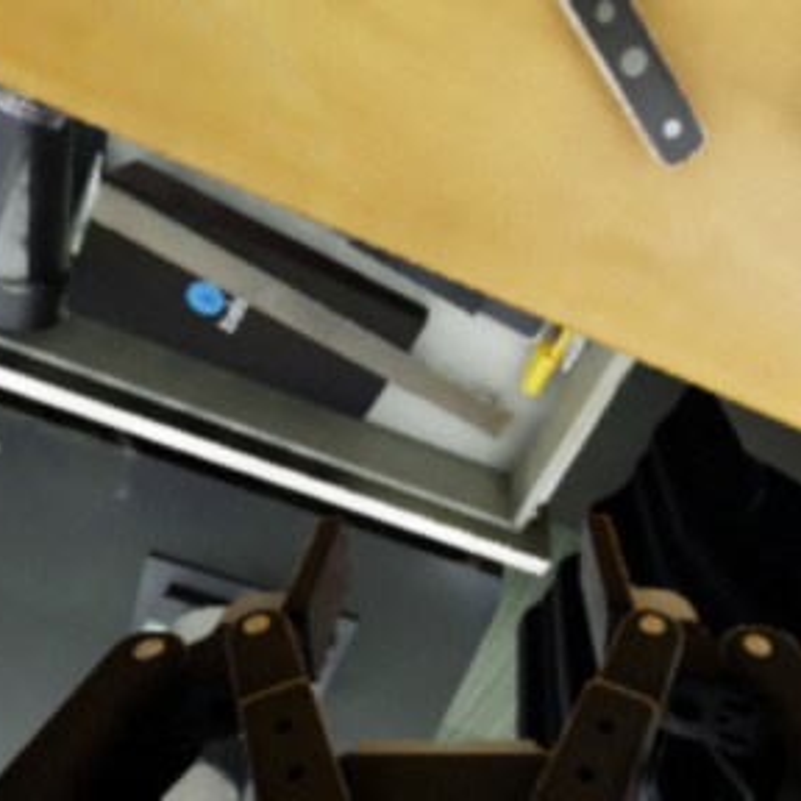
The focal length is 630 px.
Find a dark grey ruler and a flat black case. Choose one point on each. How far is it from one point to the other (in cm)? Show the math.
Dark grey ruler: at (157, 237), depth ≈ 38.8 cm
Flat black case: at (196, 196), depth ≈ 40.1 cm
Offset across the image ≈ 3.5 cm
Depth offset = 40.1 - 38.8 = 1.3 cm
Distance = √(offset across the image² + depth offset²) = √(3.5² + 1.3²) = 3.7 cm
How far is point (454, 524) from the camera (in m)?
0.46
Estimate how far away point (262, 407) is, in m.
0.46
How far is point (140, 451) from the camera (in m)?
0.57
